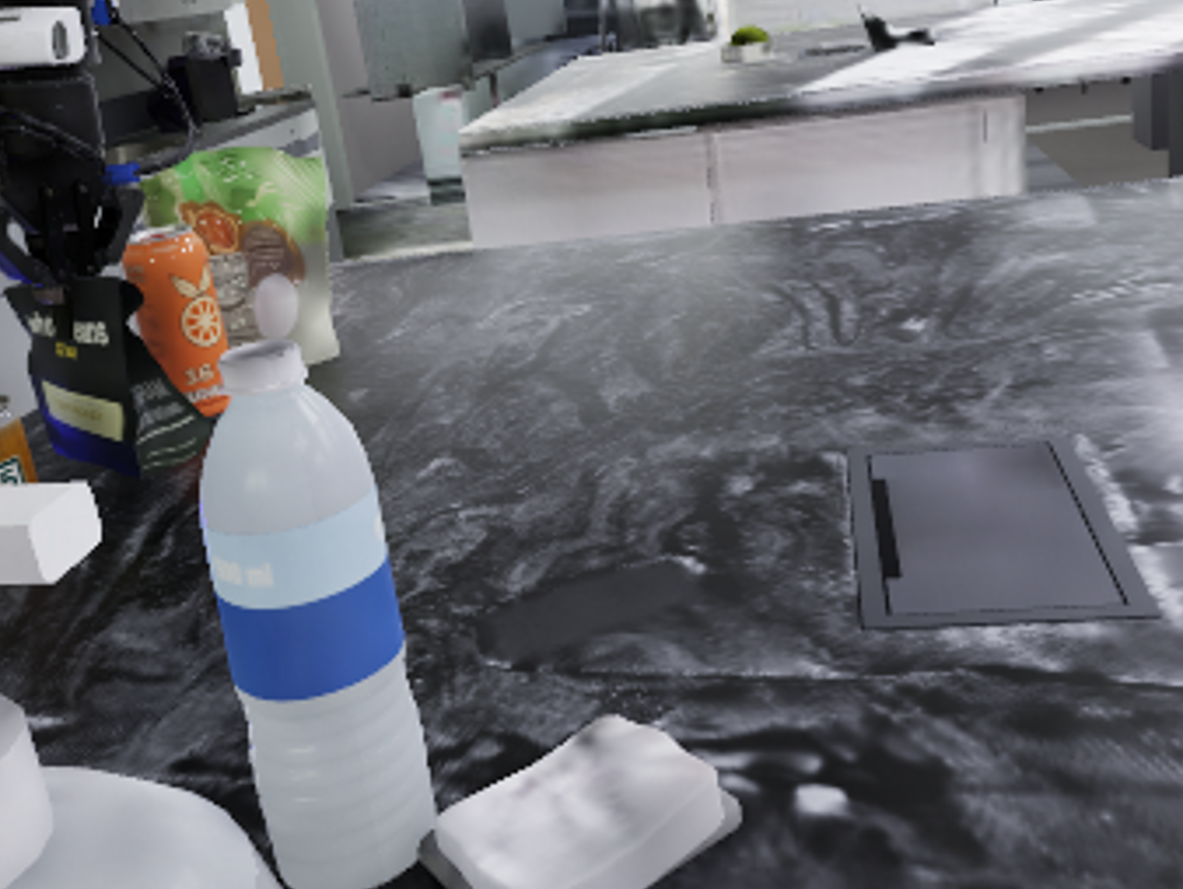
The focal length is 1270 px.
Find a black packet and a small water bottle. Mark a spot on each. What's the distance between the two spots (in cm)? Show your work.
Black packet: pixel (124, 404), depth ≈ 87.3 cm
Small water bottle: pixel (348, 673), depth ≈ 45.2 cm
Gap in the image plane ≈ 25.1 cm
Depth gap = 87.3 - 45.2 = 42.1 cm
Straight-line distance = sqrt(gap in the image plane^2 + depth gap^2) = sqrt(25.1^2 + 42.1^2) = 49.0 cm
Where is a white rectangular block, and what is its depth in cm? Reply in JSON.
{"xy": [593, 813], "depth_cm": 46.6}
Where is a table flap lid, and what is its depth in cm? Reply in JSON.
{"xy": [960, 502], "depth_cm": 71.7}
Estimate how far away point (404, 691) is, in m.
0.484
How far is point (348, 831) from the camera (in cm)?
46.6
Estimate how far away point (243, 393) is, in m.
0.435
